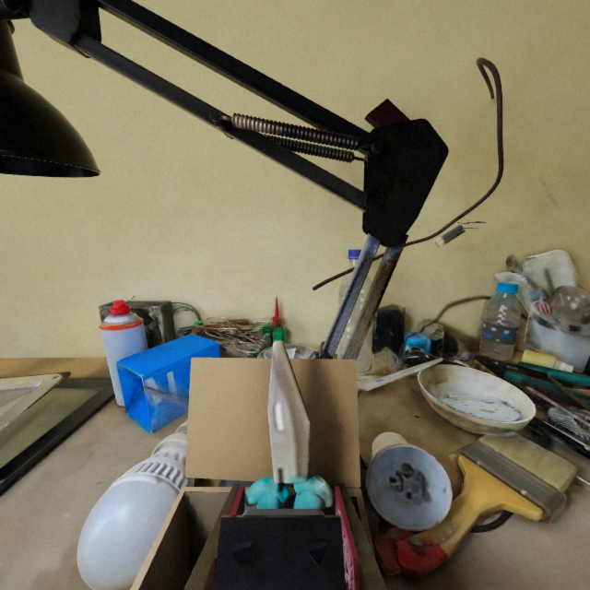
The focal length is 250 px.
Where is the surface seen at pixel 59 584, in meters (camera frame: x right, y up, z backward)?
(-0.176, -0.215, -0.187)

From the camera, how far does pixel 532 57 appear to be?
0.43 meters

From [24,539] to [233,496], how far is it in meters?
0.24

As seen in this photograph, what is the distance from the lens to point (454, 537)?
0.20 metres

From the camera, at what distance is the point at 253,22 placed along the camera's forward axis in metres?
0.41

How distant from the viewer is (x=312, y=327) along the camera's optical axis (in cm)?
53.7

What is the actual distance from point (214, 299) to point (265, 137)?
40.1cm

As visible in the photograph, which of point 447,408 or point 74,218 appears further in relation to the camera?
point 74,218

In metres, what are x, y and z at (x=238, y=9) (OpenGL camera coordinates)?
(-0.092, 0.463, -0.407)

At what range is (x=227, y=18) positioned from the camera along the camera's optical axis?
0.41 meters

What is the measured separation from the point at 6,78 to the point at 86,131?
1.150 ft

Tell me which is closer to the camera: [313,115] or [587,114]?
[313,115]

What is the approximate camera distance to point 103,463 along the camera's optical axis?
286mm

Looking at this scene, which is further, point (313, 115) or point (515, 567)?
point (515, 567)

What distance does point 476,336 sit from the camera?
0.55 m

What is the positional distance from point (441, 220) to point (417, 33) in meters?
0.31

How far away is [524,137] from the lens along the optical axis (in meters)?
0.46
